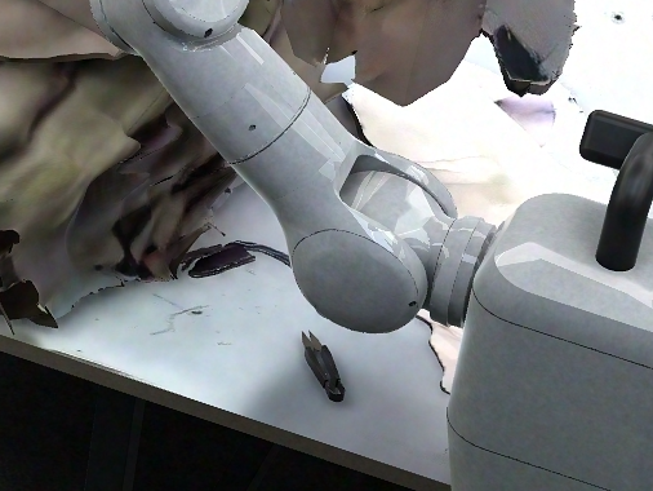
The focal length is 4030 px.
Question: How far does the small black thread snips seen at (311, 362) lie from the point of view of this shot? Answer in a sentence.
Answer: The depth is 12.6 ft.

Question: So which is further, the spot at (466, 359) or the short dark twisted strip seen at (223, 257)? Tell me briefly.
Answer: The short dark twisted strip seen at (223, 257), I'd say.

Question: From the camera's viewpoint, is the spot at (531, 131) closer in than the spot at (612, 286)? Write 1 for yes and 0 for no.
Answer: 0

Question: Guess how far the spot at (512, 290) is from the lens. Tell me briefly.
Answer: Somewhere near 10.8 ft.

